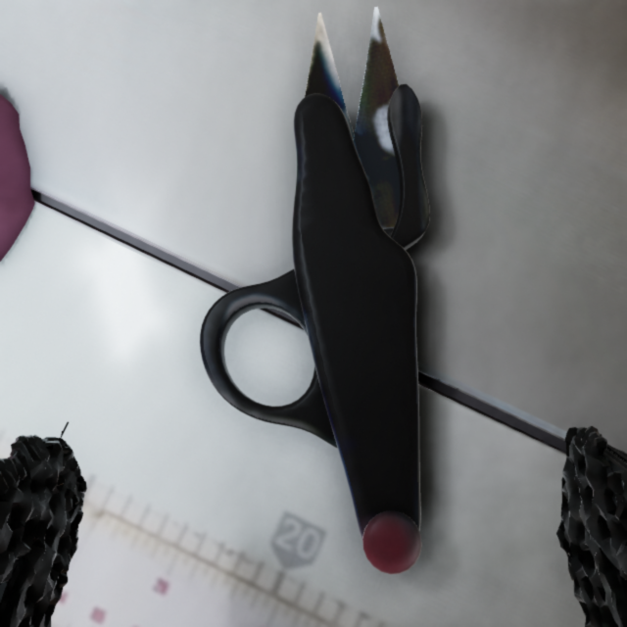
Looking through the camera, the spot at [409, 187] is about 14.3cm away.
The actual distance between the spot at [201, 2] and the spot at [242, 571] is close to 14.3cm.
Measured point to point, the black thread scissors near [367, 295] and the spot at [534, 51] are 7.9cm apart.
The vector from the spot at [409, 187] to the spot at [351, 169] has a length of 1.4cm.
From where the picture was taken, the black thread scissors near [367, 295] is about 13.8cm away.
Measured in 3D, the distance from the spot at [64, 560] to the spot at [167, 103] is 11.1cm.
